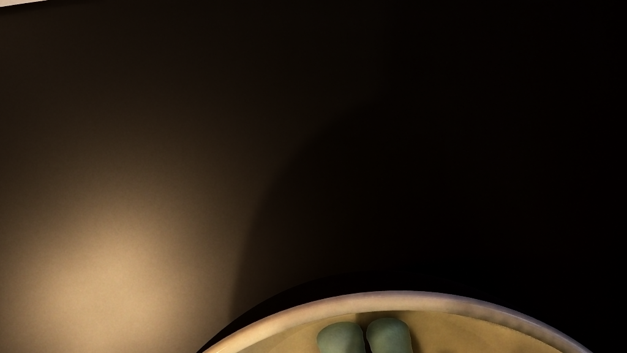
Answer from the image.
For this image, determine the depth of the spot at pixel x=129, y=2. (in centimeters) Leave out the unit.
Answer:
16.8
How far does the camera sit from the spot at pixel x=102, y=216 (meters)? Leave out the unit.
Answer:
0.180
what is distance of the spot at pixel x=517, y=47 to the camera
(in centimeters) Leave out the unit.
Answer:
17.1
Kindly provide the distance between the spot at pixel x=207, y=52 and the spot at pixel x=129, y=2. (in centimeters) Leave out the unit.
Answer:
2.2
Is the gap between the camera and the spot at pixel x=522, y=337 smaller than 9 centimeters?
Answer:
No.
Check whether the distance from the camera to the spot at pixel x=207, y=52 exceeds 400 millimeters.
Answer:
No.
